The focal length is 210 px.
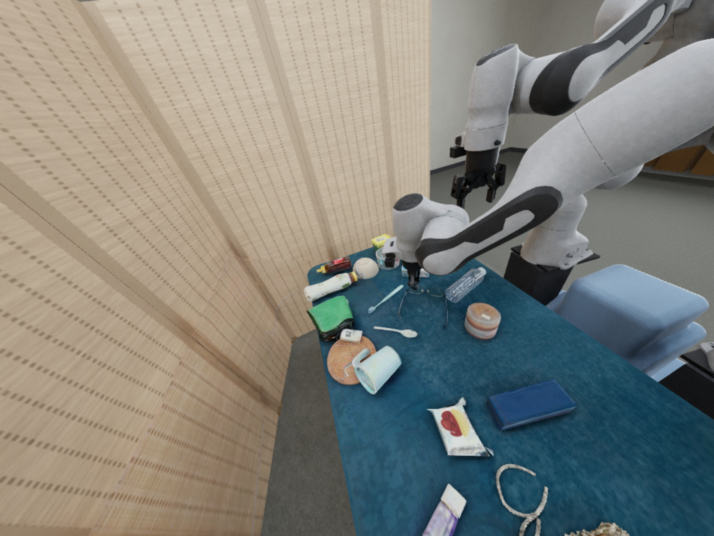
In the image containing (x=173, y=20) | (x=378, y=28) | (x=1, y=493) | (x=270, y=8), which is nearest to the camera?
(x=1, y=493)

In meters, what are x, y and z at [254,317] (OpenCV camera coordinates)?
(-0.586, 0.280, 1.197)

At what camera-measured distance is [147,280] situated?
679 mm

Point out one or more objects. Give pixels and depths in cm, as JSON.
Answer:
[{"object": "white bottle", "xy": [318, 293], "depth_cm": 83.6}, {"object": "light blue mug", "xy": [371, 381], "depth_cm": 50.0}, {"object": "clear plastic water bottle", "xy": [459, 285], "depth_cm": 71.2}]

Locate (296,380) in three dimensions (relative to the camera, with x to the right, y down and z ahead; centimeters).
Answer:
(-39.8, 73.9, 138.8)

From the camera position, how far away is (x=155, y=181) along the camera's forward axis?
767mm

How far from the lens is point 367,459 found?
44.7cm

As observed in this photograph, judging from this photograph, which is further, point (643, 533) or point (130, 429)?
point (130, 429)

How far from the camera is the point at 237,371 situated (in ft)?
3.227

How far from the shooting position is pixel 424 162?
1543 millimetres

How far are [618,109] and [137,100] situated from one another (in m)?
1.286

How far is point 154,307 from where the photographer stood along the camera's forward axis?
683 mm

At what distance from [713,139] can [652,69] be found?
0.114m

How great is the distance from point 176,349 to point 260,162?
2.804 feet

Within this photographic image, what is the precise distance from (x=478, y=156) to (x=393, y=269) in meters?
0.511

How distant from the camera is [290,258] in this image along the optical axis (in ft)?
4.303

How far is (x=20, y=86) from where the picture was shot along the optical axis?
1.606 feet

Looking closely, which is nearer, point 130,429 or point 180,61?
point 130,429
